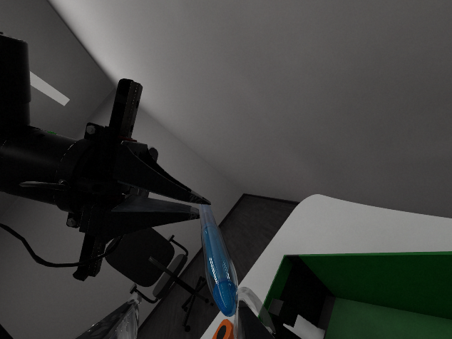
### At what distance from the camera does the blue pen near (207,210) appear? Answer in centimetres.
16.4 cm.

### Shift needed to aim at the blue pen near (207,210), excluding any forward motion? Answer in centimetres.
0.2 cm right and 0.8 cm up.

